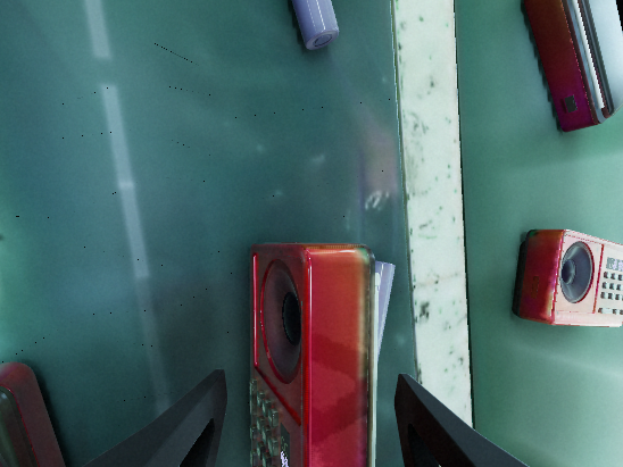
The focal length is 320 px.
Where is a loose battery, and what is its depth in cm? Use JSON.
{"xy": [324, 32], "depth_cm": 15.1}
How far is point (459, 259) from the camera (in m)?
0.219
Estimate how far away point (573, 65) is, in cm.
23.3
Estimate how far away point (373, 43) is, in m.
0.182
